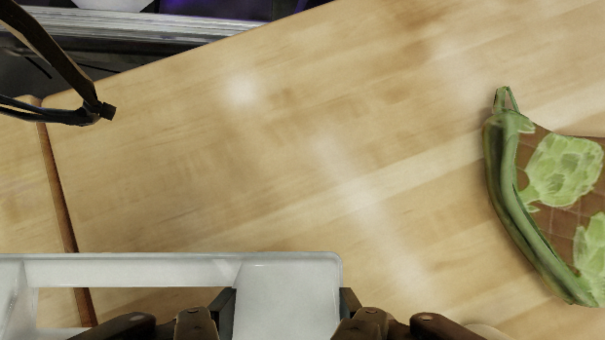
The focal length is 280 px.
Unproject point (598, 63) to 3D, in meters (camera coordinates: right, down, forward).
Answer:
(0.296, -0.106, 0.285)

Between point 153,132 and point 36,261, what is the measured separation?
0.446 feet

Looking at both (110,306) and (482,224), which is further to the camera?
(482,224)

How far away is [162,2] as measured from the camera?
0.423 m

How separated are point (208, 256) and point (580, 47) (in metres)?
0.397

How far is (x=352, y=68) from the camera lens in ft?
0.902

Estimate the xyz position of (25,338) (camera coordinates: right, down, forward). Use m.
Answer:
(-0.145, 0.089, 0.146)

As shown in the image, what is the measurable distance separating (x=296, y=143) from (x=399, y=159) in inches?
3.81

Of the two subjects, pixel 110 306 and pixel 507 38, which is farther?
pixel 507 38

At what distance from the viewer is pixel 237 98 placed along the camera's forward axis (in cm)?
26.6

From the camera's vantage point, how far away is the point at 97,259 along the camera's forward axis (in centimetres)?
15.3

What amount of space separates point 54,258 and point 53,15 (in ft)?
1.294

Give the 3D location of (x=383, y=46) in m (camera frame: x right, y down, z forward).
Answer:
(0.080, -0.123, 0.280)

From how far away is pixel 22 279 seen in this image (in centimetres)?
14.9

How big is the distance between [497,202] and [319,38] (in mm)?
224

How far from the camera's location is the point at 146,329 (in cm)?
9.7

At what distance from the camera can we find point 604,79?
28.2cm

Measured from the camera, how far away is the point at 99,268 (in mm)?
152

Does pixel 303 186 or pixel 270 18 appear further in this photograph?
pixel 270 18

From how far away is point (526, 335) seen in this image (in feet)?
0.786

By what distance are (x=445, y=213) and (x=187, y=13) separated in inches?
17.39

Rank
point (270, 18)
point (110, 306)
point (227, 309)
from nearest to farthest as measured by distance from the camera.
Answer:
point (227, 309), point (110, 306), point (270, 18)

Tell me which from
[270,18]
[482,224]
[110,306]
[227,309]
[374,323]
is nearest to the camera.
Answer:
[374,323]
